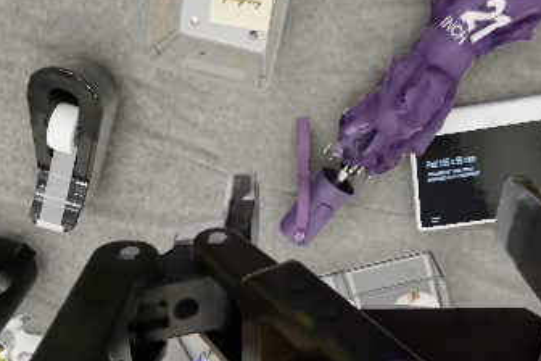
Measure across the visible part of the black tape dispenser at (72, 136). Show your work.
Actual size ≈ 15.7 cm
Opposite edges: (72, 61), (72, 228)
Apparent size = 228 - 61 = 167 px
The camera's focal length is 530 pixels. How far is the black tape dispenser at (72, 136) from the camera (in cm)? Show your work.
Depth = focal length * actual size / apparent size = 530 * 15.7 / 167 = 49.8 cm
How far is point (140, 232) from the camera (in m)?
0.58
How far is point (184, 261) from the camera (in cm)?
11.9
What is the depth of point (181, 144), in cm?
51.7
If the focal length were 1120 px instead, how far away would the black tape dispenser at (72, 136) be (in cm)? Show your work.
Depth = focal length * actual size / apparent size = 1120 * 15.7 / 167 = 105.3 cm
